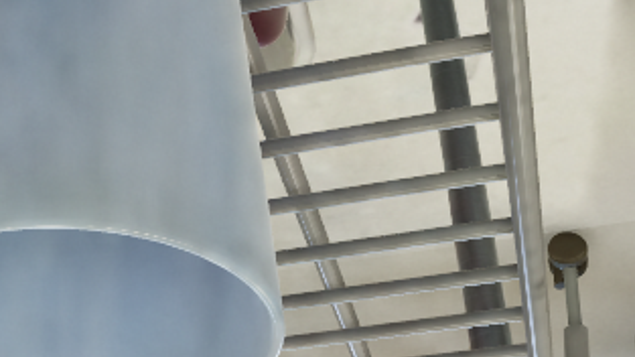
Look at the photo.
<question>farther from camera: the light blue cup at pixel (108, 134) than the spot at pixel (244, 345)? Answer yes or no.</question>
<answer>No</answer>
<question>Determine whether the spot at pixel (619, 232) is positioned farther from the camera than the spot at pixel (96, 39). Answer yes or no.</question>
<answer>Yes</answer>
<question>If I drew a straight line from the spot at pixel (447, 145) to the light blue cup at pixel (108, 134), how long would it be (inches)?</question>
<answer>Approximately 26.1 inches.</answer>
<question>Using depth, how far is the spot at pixel (518, 325) from the spot at pixel (619, 232) (inches)?</question>
<answer>10.9 inches or so.</answer>
<question>What is the direct line distance between the spot at pixel (65, 335) and the spot at pixel (96, 39) (inches)?</question>
<answer>It comes to 1.9 inches.</answer>
<question>Where along the depth axis is the spot at pixel (447, 145), counting from the camera (inches)?</question>
<answer>Roughly 30.5 inches.</answer>
